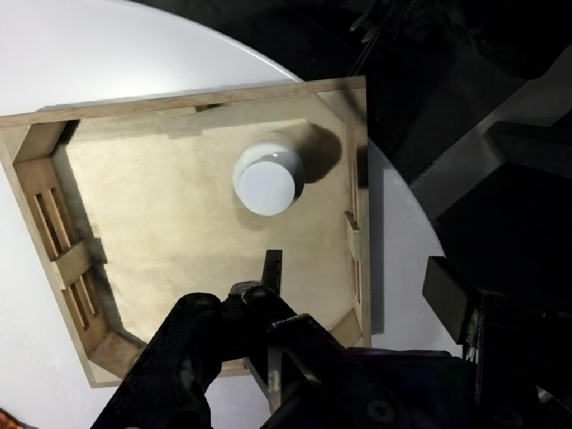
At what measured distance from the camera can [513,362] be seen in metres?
0.08

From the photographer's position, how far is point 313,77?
1310 millimetres

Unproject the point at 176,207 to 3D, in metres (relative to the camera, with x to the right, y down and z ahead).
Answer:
(-0.111, -0.007, 0.344)

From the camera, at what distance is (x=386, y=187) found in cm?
34.1

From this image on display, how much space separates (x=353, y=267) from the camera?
0.36 meters

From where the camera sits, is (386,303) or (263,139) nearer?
(263,139)

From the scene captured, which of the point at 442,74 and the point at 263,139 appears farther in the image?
the point at 442,74

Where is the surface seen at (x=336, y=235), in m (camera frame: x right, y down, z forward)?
(0.053, 0.022, 0.356)

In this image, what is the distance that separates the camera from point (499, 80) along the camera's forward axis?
1332 mm

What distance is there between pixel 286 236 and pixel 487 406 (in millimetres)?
289

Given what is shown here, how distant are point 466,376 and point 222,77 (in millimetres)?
292

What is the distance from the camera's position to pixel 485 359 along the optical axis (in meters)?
0.09

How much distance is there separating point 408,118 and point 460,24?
3.483 feet

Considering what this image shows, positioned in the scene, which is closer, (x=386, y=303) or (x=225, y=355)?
(x=225, y=355)

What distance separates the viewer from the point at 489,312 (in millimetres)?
111

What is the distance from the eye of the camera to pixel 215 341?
0.361 ft

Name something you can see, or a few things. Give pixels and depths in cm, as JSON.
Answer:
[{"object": "white lid", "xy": [273, 180], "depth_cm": 23.3}]

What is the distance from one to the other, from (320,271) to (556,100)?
152.0 cm
